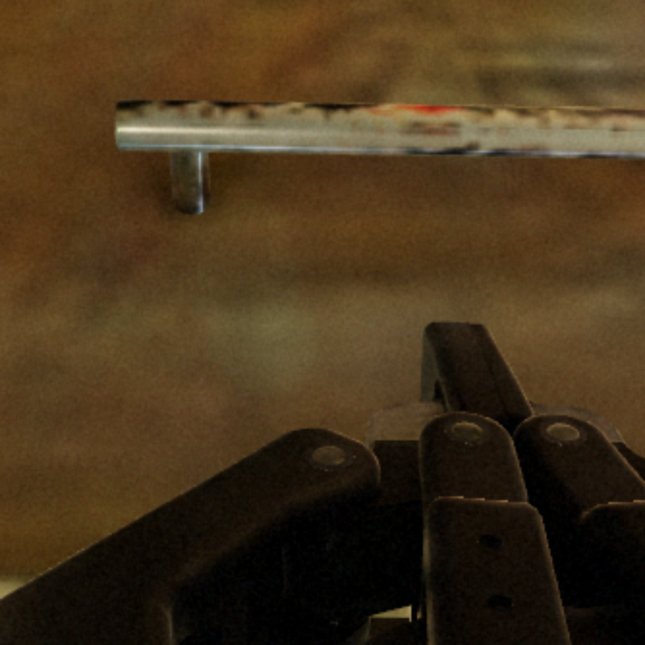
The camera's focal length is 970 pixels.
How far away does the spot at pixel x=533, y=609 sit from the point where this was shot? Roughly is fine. Close to 3 inches.
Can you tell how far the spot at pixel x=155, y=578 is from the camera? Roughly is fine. It's 4 inches away.
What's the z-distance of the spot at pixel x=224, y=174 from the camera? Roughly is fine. Its depth is about 10 inches.
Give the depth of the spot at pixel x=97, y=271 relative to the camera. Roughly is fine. Estimated at 9 inches.
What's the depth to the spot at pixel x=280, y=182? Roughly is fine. Around 10 inches.
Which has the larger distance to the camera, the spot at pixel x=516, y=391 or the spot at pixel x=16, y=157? the spot at pixel x=16, y=157
